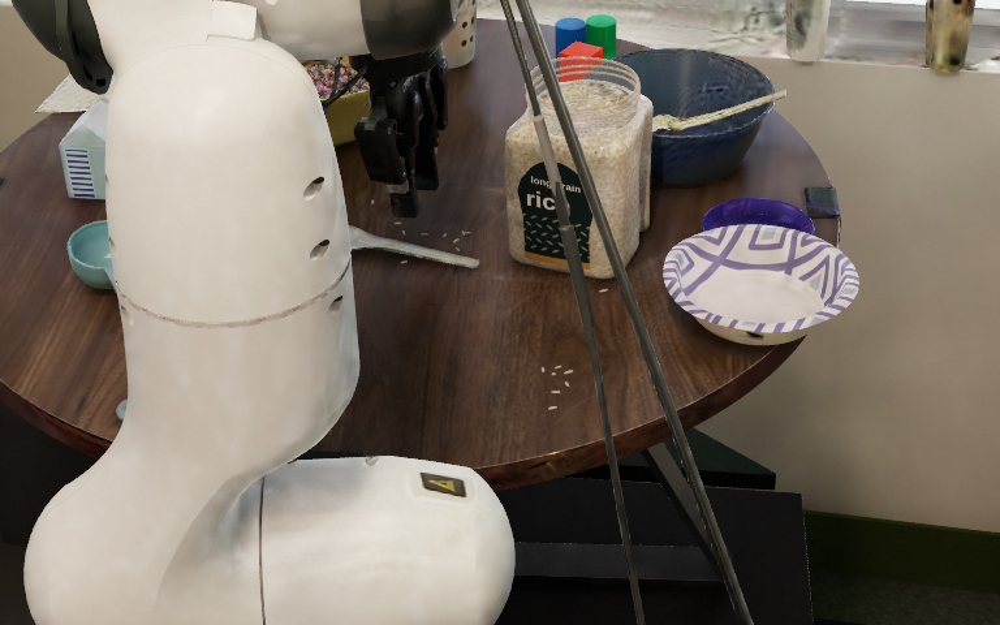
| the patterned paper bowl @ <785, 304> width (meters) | 0.15 |
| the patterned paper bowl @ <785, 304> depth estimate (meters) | 1.33 |
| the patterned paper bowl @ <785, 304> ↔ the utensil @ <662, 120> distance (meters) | 0.26 |
